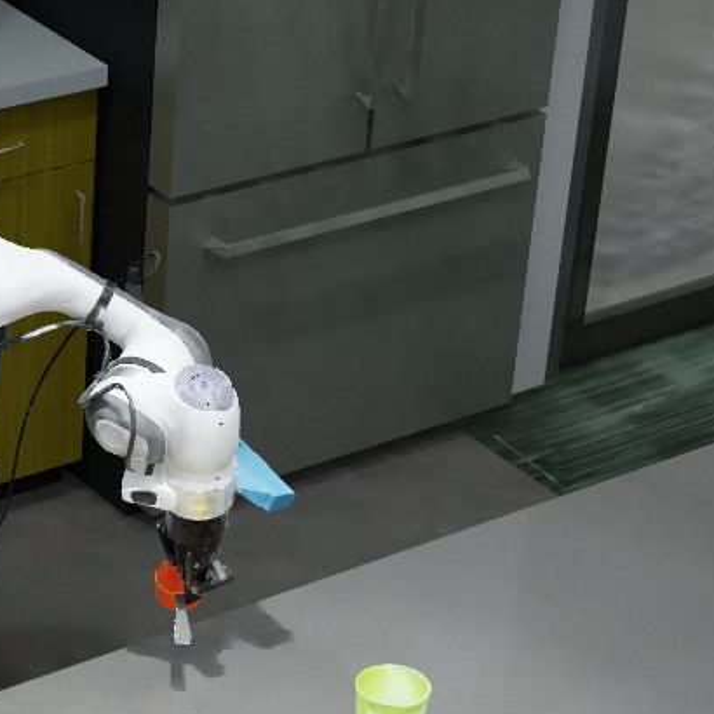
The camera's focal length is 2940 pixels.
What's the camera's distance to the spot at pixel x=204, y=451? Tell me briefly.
The camera is 10.9 feet from the spot at pixel x=204, y=451.
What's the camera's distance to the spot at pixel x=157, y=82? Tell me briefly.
The camera is 17.0 feet from the spot at pixel x=157, y=82.
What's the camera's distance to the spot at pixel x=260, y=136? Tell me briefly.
The camera is 17.5 feet from the spot at pixel x=260, y=136.
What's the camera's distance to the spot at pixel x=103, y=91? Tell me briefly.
The camera is 17.5 feet from the spot at pixel x=103, y=91.
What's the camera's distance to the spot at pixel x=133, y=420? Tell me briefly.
The camera is 10.8 feet from the spot at pixel x=133, y=420.
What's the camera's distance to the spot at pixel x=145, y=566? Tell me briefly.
The camera is 18.0 feet from the spot at pixel x=145, y=566.
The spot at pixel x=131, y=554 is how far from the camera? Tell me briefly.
Estimated at 18.2 feet.
